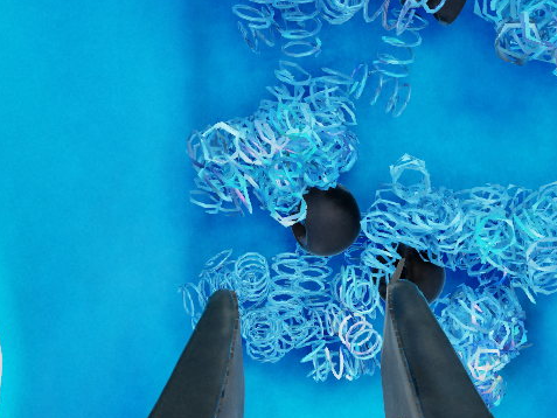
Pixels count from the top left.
Input: Is the spot at (60,72) farther from the camera than the spot at (321,244), or is it the other way around?
Output: the spot at (321,244)
Input: Is the spot at (132,280) farther from the camera than the spot at (523,294), or is it the other way around?
Output: the spot at (523,294)
Input: Is the spot at (271,173) farther from the camera than the spot at (60,314), or is it the other way around?
Output: the spot at (271,173)
Input: please estimate depth for the spot at (127,113)
Output: 106 mm
Input: How far is the spot at (271,173) to the spot at (132,280)?
Output: 32 mm
Input: Judging from the image, how far is the spot at (127,113) from the spot at (60,314)?
Output: 32 mm
